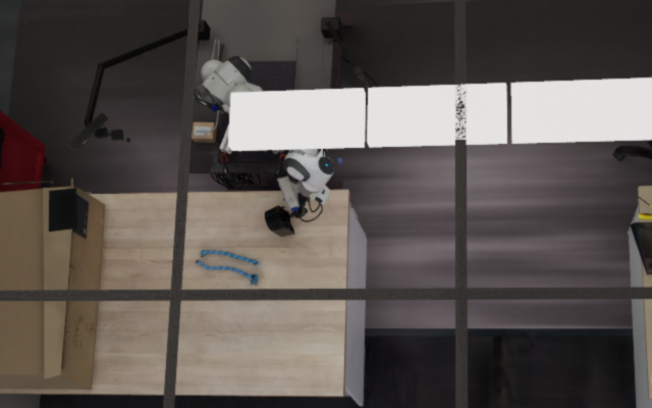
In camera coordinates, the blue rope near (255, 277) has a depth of 4.43 m.
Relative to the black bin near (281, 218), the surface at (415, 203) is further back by 0.82 m.
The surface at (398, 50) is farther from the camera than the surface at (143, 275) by 1.00 m.
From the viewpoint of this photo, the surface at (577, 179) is 5.22 m away.
